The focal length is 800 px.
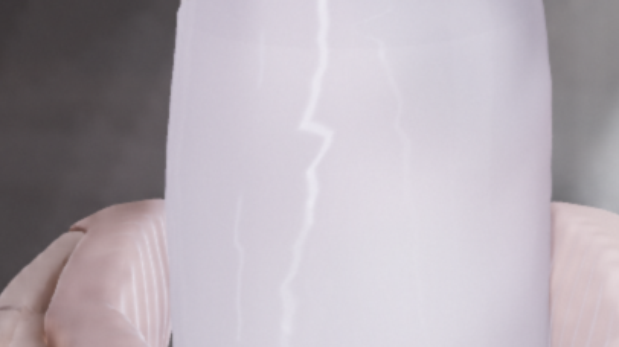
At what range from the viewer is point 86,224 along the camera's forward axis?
0.123m

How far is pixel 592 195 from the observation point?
0.169 metres

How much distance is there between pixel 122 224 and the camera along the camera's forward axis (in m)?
0.118

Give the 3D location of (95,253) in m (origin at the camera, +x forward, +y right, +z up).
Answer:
(0.109, -0.029, -0.011)

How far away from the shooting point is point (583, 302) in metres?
0.117

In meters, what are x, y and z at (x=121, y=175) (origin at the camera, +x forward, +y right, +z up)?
(0.201, -0.047, -0.001)

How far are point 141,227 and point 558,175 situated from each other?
0.311ft

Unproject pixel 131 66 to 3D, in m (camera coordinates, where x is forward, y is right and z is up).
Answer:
(0.201, -0.044, 0.027)

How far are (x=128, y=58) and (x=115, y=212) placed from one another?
0.262 feet

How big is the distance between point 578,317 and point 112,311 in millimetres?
68

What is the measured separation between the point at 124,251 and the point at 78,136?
10.4cm

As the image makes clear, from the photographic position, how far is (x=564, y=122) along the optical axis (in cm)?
17.1

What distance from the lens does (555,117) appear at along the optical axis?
0.563 feet

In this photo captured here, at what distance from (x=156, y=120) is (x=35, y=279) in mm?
94

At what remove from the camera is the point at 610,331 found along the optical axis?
103 mm

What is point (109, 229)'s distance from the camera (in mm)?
117

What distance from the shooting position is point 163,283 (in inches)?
5.05
